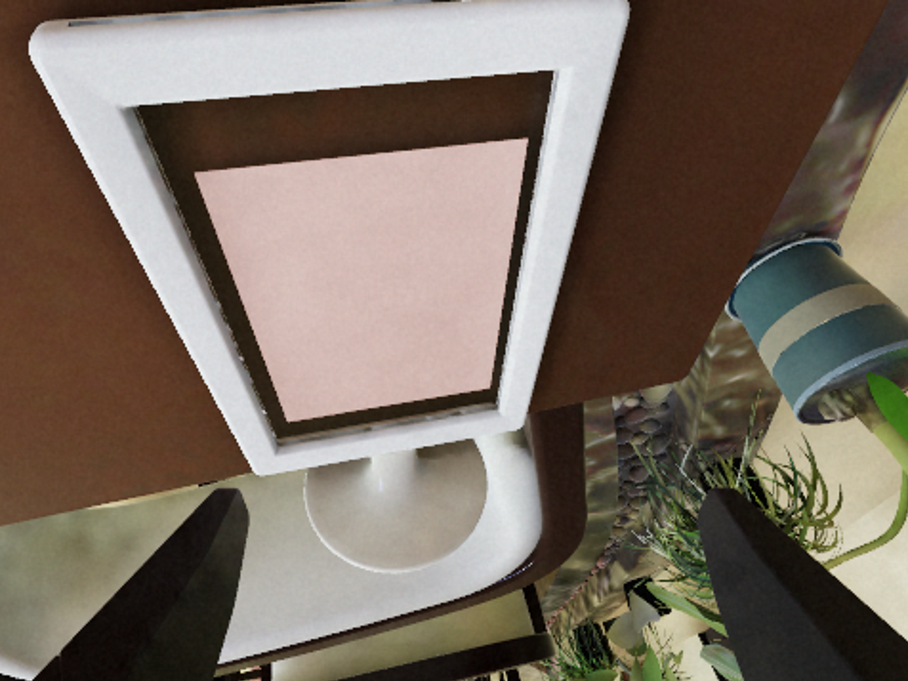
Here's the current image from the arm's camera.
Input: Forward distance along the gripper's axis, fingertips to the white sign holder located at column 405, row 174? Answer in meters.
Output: 0.073 meters
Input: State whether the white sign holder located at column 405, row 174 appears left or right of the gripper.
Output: Left
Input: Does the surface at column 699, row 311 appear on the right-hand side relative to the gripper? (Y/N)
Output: Y
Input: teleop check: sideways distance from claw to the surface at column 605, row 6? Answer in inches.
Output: Right: 1.1 inches
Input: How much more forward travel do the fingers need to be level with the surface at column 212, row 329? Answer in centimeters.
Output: 6.6 centimeters
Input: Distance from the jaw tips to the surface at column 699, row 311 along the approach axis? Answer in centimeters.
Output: 12.2 centimeters
